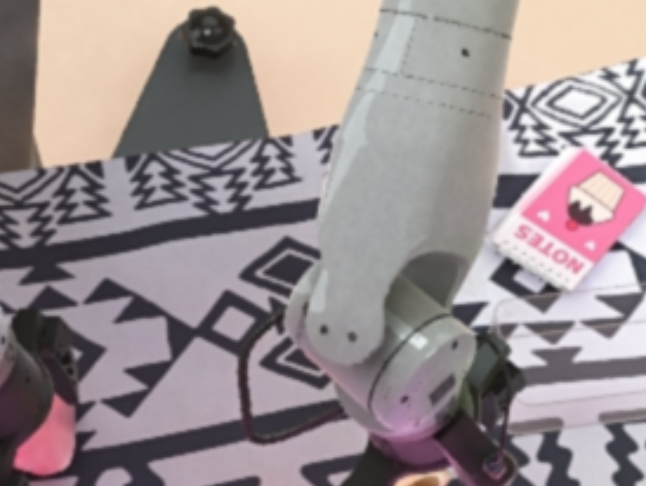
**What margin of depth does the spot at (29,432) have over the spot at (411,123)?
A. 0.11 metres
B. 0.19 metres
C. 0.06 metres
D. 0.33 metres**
D.

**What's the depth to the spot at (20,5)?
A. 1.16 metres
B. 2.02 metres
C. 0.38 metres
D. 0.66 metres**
B.

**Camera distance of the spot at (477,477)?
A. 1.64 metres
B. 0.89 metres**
A.

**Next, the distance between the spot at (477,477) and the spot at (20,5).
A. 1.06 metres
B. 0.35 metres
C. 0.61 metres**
C.

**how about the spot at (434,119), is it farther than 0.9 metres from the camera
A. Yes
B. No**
A.

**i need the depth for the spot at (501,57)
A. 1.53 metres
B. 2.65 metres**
A.

